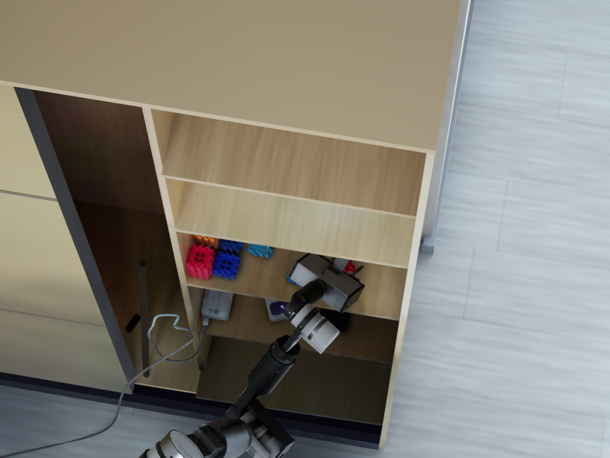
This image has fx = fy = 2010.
How far does the long cable at (156, 362) lie from the point of view of this shot in metres? Just the number. Answer: 4.56
Can you tell if pixel (546, 435) is more than 4 metres away from the camera? Write 1 for yes and 0 for no. Answer: 1
Along the viewing direction, how far away is pixel (51, 265) in metres? Just the number. Answer: 4.22
